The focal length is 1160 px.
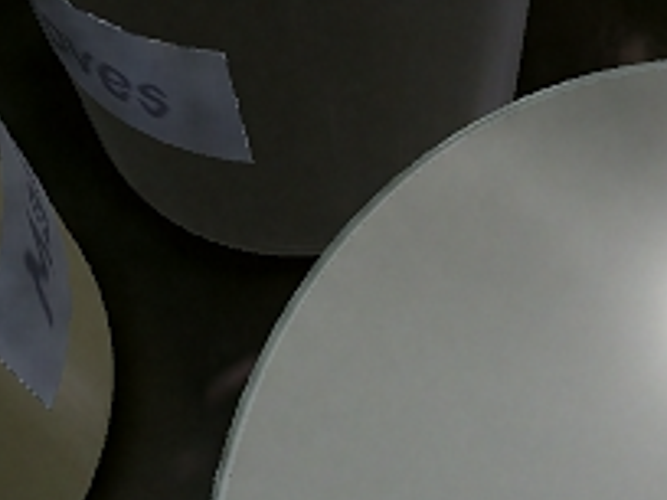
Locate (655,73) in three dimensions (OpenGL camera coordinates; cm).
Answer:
(2.6, 1.4, -9.0)

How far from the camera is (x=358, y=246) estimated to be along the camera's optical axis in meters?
0.09

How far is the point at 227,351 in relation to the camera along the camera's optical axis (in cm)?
20.3

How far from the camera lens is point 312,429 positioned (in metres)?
0.08

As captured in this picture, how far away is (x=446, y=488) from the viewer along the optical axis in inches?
3.09

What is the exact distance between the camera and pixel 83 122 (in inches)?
8.73

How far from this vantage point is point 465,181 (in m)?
0.09

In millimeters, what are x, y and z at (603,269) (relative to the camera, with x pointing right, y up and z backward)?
(20, -2, -83)

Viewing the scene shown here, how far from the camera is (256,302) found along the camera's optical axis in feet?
0.68

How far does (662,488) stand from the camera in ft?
0.25

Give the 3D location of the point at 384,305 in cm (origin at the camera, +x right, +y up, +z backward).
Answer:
(0.4, -0.4, -8.4)

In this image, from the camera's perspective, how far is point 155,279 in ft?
0.69
